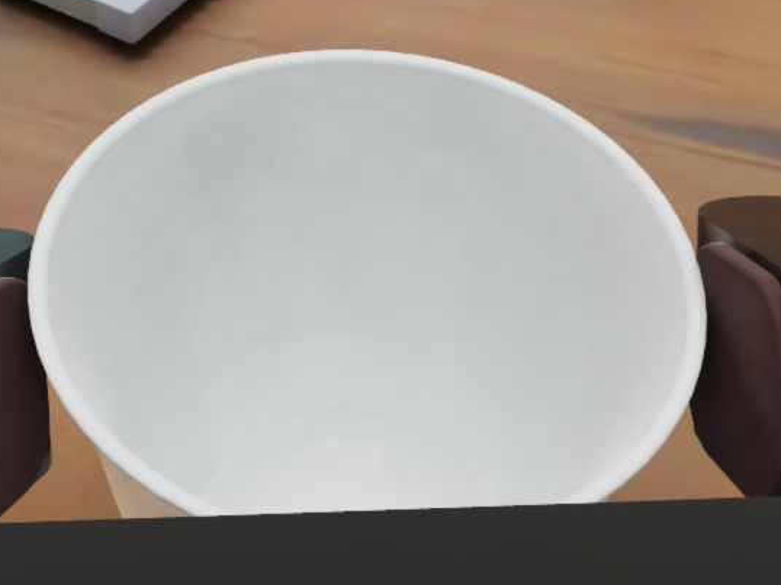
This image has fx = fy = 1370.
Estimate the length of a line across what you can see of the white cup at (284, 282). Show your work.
Physical size ~ 9.0 cm
Opposite edges: (27, 291), (699, 268)
Size in pixels = sqrt((699 - 27)**2 + (291 - 268)**2) = 672 px
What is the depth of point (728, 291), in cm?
17.7
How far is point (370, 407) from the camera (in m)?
0.248
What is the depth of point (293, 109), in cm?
21.9
